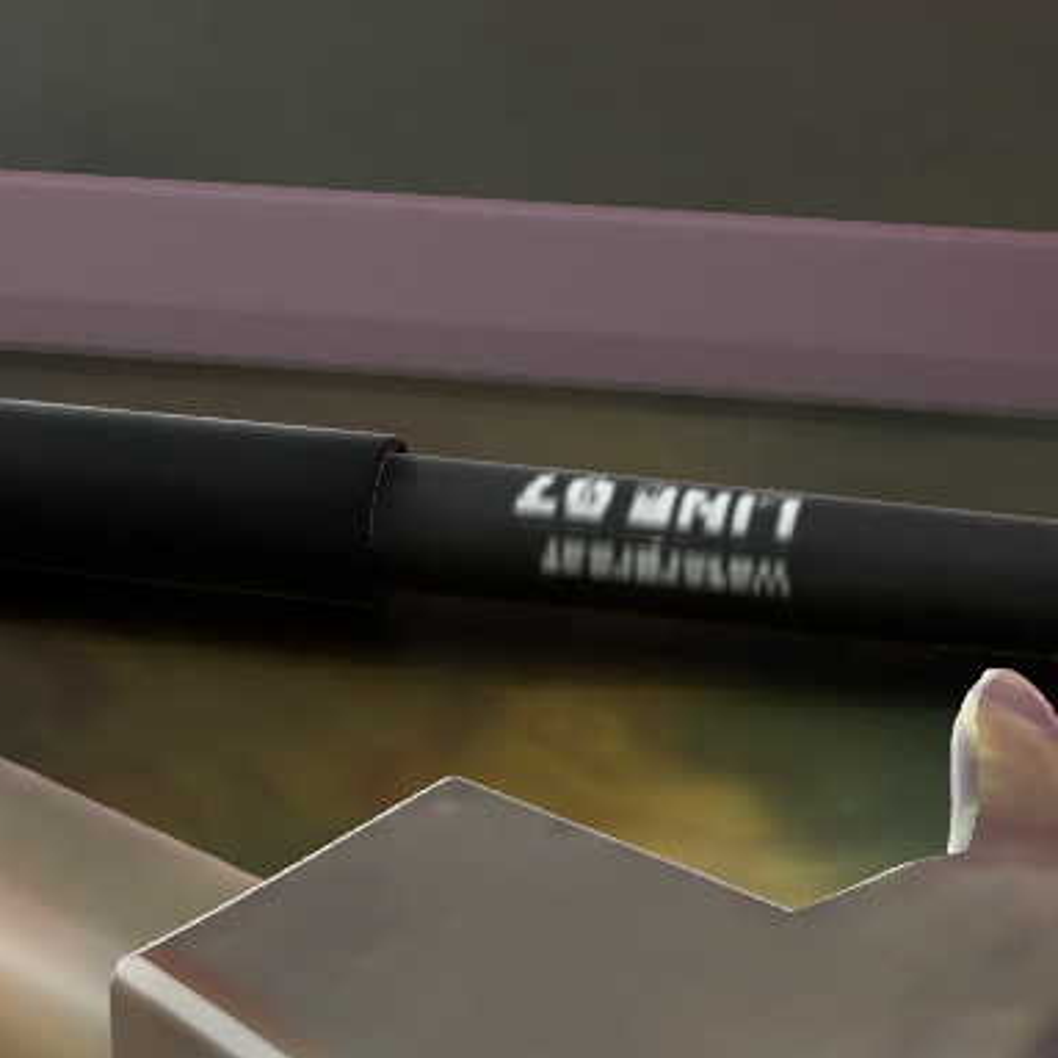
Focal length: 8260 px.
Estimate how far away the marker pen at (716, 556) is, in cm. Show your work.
Actual size ≈ 1.0 cm
Opposite edges: (710, 623), (724, 486)
Size in the image = √((724 − 710)² + (623 − 486)²) = 138 px
Depth = focal length × actual size / size in the image = 8260 × 1.0 / 138 = 59.9 cm
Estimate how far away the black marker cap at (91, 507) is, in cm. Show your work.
Actual size ≈ 1.3 cm
Opposite edges: (85, 574), (101, 409)
Size in the image = √((101 − 85)² + (574 − 409)²) = 166 px
Depth = focal length × actual size / size in the image = 8260 × 1.3 / 166 = 64.7 cm
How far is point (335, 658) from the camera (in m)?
0.622
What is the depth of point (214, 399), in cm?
66.6
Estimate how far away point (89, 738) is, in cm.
61.2
